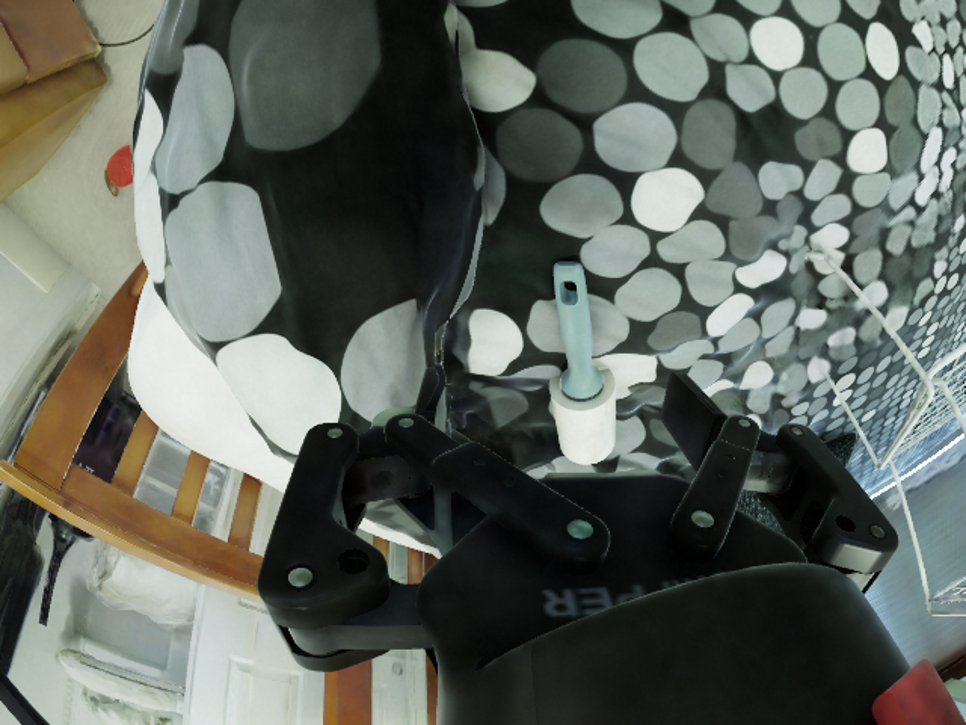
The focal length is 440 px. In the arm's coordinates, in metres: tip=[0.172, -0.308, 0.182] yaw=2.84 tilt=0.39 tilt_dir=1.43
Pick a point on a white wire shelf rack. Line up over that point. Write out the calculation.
White wire shelf rack: at (892, 450)
Spot straight below the gripper: (512, 212)
Gap right in the image ≈ 0.404 m
Gap up in the image ≈ -0.137 m
Image right, in the arm's axes = (cos(yaw), sin(yaw)) = (cos(2.84), sin(2.84)) = (-0.955, 0.297)
Image up, in the arm's axes = (-sin(yaw), cos(yaw)) = (-0.297, -0.955)
Move = gap right × image right + gap up × image up = 0.404 × (-0.955, 0.297) + (-0.137) × (-0.297, -0.955) = (-0.345, 0.251) m
Goal = tip + move = (0.172, -0.308) + (-0.345, 0.251) = (-0.173, -0.057) m
Distance to move = √((-0.345)² + 0.251²) = 0.427 m
Lined up before moving (within 0.02 m)? 0.427 ≥ 0.02, so no
